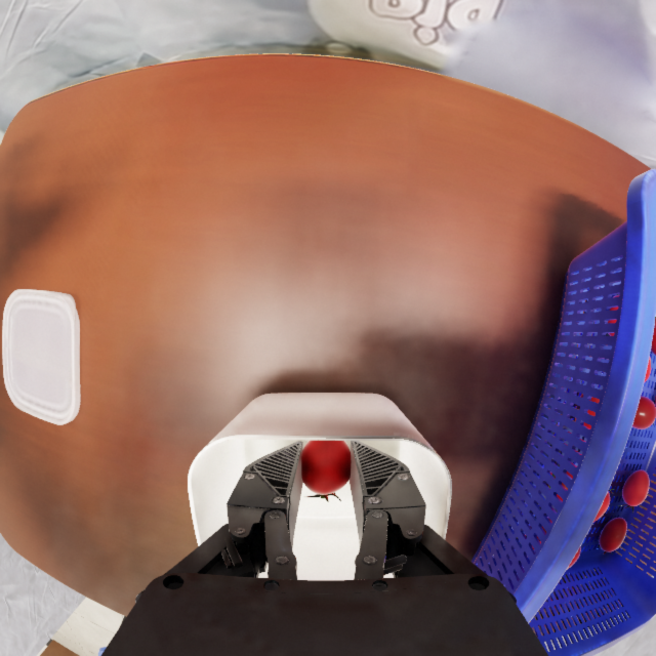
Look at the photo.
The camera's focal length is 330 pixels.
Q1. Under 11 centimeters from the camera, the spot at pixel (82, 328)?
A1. No.

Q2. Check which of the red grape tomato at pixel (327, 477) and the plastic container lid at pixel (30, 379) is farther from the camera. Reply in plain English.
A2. The farther one is the plastic container lid.

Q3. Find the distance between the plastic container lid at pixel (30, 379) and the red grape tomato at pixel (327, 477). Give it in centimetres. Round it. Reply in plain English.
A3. It's about 28 centimeters.

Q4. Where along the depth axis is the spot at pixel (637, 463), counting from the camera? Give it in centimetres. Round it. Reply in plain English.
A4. That's 20 centimeters.

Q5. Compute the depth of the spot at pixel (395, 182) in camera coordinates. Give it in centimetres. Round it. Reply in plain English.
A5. 21 centimeters, roughly.

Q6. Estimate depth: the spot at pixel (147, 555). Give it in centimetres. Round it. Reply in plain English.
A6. About 22 centimeters from the camera.

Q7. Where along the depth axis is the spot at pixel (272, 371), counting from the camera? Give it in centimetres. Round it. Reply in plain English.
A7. 21 centimeters, roughly.

